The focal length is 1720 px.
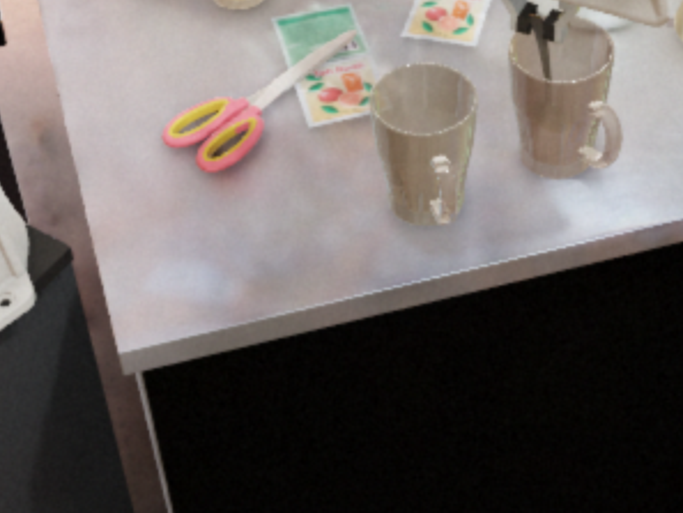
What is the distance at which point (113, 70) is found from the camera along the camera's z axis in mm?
1492

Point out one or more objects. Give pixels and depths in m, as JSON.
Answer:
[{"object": "sachet", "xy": [320, 26], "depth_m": 1.509}, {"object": "translucent mug", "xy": [426, 100], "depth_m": 1.336}]

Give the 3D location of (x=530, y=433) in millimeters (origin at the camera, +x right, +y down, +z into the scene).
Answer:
(167, 156, 1523)

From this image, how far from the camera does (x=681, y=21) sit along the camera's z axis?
146.2 centimetres

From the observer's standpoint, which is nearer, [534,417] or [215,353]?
[215,353]

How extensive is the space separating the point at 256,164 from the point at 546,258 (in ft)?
0.82

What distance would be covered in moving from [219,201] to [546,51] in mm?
290

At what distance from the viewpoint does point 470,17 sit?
1.51m

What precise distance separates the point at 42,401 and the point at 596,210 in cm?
47.6

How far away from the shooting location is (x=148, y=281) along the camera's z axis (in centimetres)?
132.5

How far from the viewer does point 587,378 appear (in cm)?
148.6

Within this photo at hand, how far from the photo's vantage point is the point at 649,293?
142.3 centimetres

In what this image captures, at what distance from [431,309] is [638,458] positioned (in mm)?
345

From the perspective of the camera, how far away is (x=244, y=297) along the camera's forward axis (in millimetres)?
1308

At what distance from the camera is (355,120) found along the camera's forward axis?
143.3cm

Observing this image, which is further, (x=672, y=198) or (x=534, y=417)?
(x=534, y=417)

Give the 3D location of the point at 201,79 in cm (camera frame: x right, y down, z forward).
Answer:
(-12.0, -15.2, 147.8)
